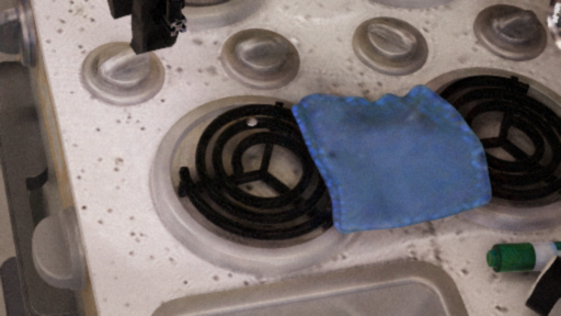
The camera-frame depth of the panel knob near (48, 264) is 72.5 centimeters.
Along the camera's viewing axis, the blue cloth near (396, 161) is 72.4 centimeters out.
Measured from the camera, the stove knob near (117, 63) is 74.3 centimeters away.
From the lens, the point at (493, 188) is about 72.4 centimeters away.
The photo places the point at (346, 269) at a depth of 69.2 centimeters.
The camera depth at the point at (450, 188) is 71.7 centimeters.
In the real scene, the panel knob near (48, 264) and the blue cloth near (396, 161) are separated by 22.7 centimeters, point to point.
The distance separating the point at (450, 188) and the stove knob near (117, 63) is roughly 22.6 centimeters.
